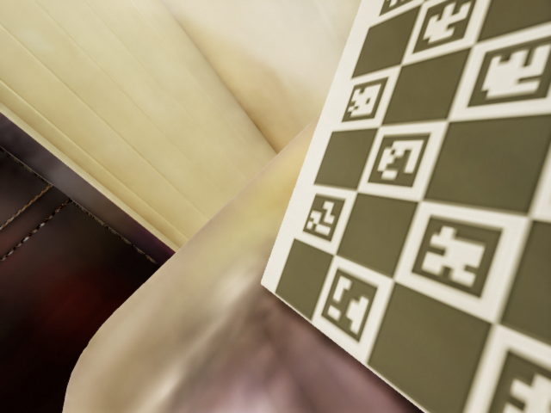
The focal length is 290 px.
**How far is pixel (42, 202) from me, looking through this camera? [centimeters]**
24.1 cm

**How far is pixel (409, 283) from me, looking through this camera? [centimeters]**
6.2 cm

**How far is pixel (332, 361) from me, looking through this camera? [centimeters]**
7.2 cm

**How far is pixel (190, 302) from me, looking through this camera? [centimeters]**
12.7 cm

